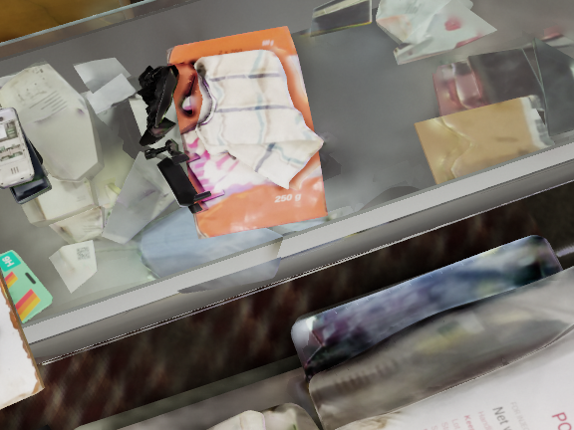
Operator: What's the z-distance of the orange packet at column 241, row 211 from the camera, in cm?
Robot: 99.1 cm
Operator: depth of the silver phone at column 6, row 140
Report lengths in cm.
Robot: 95.8 cm
Operator: Measure the checked cloth at column 254, row 100 to the orange packet at column 241, row 211, straight line. Report lengths in cm.
Robot: 18.5 cm
Operator: Next, the distance between the black clamp at column 173, row 178 and the silver phone at column 6, row 140. Report lengths in cm.
Robot: 26.9 cm
Operator: Estimate, in the real 3D scene, the distance from pixel column 160, row 82 to pixel column 207, row 406. Report lengths in cm.
Robot: 100.8 cm
